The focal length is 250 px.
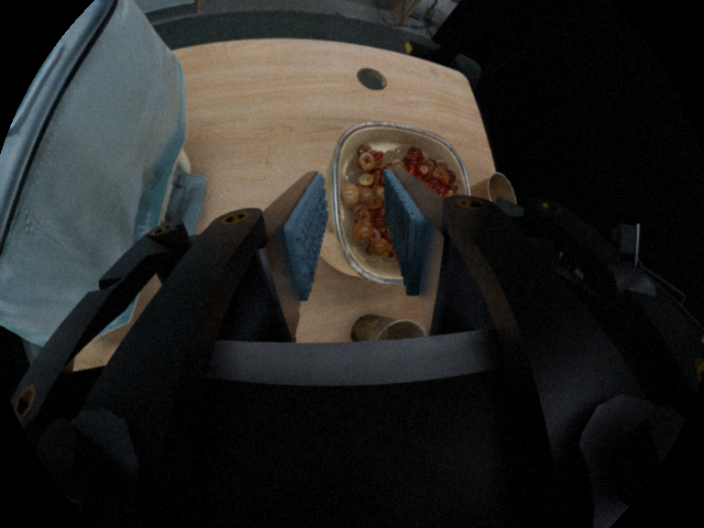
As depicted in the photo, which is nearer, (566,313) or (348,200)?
(566,313)

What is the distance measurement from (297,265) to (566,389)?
0.057 m

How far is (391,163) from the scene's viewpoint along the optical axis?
0.210 m

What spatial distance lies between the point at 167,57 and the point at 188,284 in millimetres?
190

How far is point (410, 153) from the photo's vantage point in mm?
211

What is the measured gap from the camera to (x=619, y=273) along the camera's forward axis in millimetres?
21

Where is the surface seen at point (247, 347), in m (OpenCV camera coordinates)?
(-0.011, 0.009, 0.024)

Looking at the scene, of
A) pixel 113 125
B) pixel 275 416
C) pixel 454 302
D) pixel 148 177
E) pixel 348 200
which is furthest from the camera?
pixel 348 200

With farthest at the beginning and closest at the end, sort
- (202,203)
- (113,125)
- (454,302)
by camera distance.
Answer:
(202,203), (113,125), (454,302)

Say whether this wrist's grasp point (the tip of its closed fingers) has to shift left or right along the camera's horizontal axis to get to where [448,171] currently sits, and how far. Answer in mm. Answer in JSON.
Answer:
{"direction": "right", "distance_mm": 96}

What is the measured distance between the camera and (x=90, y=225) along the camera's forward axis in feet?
0.249

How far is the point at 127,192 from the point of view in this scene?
0.348 feet

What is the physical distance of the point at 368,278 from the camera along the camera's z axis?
19.3 centimetres

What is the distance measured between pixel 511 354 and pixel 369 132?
22.2 cm

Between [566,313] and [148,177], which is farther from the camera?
[148,177]

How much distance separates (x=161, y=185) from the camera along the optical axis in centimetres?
14.7

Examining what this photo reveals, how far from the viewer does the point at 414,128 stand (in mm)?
209

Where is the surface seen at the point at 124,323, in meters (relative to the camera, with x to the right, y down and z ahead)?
(-0.173, 0.045, 0.134)

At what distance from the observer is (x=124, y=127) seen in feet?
0.266

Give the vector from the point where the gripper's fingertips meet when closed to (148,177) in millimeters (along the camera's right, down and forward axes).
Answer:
(-139, -28, 17)

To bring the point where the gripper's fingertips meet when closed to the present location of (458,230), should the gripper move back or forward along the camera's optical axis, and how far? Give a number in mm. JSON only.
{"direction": "back", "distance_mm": 73}

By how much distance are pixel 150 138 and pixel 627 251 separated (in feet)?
1.151

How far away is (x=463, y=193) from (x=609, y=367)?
0.836 ft

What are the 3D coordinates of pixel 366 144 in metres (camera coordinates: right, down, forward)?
(0.013, -0.108, 0.211)

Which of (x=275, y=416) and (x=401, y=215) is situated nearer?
(x=275, y=416)

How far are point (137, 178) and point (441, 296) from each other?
6.92 inches

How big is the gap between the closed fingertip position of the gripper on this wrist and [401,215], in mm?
46
